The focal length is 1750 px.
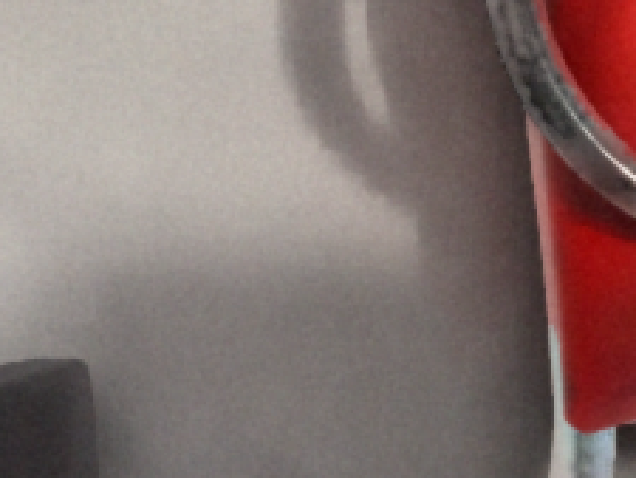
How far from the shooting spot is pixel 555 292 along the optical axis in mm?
87

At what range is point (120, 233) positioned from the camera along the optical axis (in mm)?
97

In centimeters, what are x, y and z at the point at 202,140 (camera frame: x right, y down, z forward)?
(-0.6, -0.5, 9.5)

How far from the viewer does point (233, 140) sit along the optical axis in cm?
9.5

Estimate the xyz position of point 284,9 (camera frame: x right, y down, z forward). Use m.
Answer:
(-0.002, -0.012, 0.092)

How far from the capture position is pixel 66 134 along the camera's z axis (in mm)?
95

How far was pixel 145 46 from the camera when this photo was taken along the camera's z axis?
0.093 m

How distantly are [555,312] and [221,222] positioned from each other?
0.020 metres

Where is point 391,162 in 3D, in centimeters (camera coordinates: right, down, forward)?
(0.4, -0.4, 9.5)

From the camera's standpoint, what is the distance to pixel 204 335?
9.9 centimetres

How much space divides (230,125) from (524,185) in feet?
0.053

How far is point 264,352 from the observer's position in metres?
0.099

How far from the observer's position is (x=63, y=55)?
0.094 meters

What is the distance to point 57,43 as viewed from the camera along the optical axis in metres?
0.094
